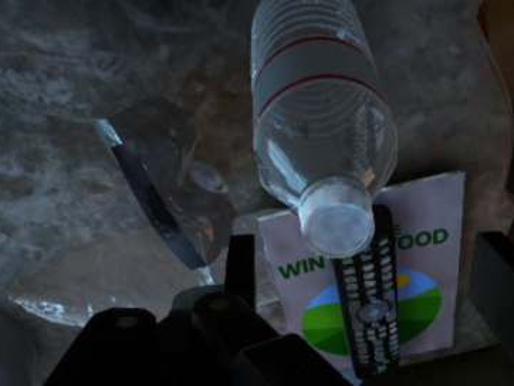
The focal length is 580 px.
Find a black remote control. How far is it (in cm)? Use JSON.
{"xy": [365, 308], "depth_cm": 47.0}
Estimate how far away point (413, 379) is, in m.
0.580
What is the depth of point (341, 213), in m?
0.209
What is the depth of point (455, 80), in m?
0.385
